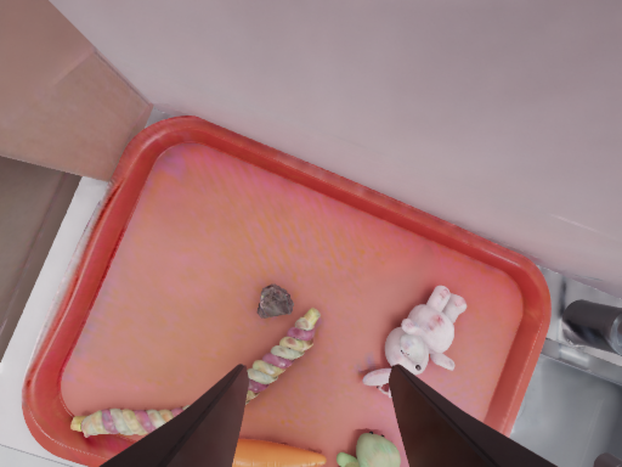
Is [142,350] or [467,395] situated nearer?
[142,350]

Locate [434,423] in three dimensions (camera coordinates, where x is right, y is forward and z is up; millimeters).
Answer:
(31, 73, -47)

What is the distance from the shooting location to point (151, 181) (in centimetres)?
25.7

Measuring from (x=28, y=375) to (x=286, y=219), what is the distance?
0.789 ft

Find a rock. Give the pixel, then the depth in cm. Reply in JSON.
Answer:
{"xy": [275, 299], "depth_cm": 23.6}

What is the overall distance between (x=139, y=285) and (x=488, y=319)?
0.325 m

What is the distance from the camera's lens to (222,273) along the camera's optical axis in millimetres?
261

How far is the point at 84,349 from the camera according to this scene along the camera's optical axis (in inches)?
9.87

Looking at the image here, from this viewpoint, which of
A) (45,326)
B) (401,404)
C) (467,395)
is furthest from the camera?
(467,395)

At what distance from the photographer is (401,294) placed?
0.903 ft

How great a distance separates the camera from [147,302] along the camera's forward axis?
25.6 centimetres

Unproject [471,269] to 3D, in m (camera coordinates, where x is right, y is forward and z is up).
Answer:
(0.155, 0.281, -0.034)

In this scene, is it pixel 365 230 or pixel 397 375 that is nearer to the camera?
pixel 397 375

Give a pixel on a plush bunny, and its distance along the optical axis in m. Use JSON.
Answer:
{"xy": [402, 345], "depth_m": 0.240}

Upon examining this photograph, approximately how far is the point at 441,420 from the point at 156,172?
0.887 ft

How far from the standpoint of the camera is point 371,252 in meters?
0.273

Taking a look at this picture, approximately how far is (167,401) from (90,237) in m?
0.154

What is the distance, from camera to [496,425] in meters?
0.272

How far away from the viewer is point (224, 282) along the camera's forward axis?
10.29 inches
